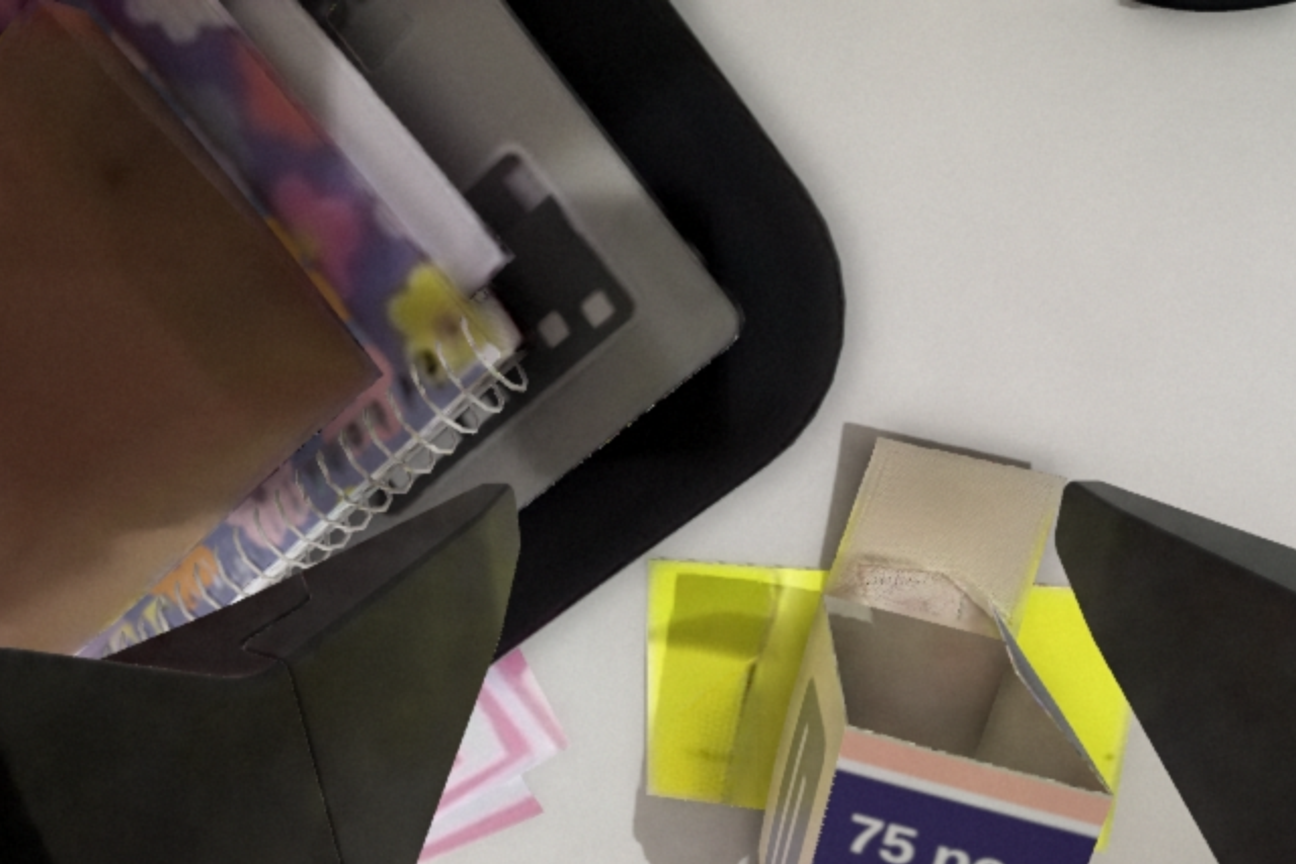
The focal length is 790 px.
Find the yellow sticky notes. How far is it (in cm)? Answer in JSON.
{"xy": [709, 632], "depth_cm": 22.0}
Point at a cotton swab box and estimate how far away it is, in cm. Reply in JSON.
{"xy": [920, 666], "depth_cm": 21.1}
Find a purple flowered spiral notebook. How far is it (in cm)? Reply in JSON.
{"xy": [383, 205], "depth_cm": 15.9}
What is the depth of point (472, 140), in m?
0.17
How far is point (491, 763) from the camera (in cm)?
24.3
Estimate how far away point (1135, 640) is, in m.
0.09
